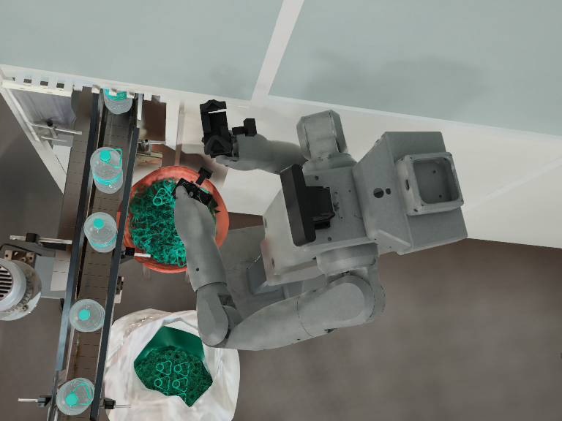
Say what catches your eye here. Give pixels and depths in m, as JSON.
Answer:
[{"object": "dark conveyor guide rails", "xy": [73, 260], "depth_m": 1.912}, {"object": "water bottle", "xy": [108, 240], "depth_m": 1.863}]

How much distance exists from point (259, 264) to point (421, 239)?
1186mm

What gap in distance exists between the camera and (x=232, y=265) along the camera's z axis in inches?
110.66

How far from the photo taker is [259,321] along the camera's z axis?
1.592 m

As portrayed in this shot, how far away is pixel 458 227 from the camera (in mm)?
1407

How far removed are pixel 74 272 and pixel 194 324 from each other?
0.582m

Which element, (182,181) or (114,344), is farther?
(114,344)

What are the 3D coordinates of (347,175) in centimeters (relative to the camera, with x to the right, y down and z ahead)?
(15.8, -8.4, 145.7)

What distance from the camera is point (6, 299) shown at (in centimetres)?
174.5

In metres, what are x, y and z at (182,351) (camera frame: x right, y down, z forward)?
(-0.420, 0.602, 2.634)

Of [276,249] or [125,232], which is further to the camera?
[125,232]

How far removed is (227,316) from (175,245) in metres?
0.533

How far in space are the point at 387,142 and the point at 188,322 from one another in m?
1.248

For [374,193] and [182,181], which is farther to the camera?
[182,181]

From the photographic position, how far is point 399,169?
4.510 ft

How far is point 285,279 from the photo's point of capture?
2005 millimetres

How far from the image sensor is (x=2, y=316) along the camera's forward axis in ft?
6.356

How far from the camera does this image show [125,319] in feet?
8.383
